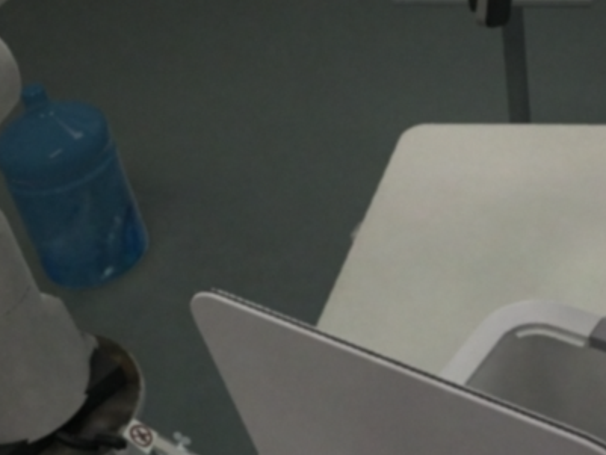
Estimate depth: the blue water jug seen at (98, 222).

235.0 cm.

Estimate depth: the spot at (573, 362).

53.2 cm.

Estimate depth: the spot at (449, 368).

51.6 cm.

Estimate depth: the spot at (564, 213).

113.1 cm.

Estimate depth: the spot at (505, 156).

124.1 cm.

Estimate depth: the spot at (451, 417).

26.7 cm.

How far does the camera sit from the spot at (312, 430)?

Approximately 32.8 cm.

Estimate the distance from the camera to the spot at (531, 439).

Roughly 25.0 cm from the viewpoint.

